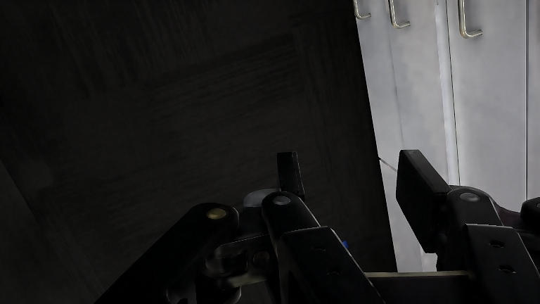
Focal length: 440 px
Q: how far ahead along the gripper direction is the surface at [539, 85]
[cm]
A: 33.6cm
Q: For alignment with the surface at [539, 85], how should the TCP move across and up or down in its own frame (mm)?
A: Right by 283mm; down by 46mm
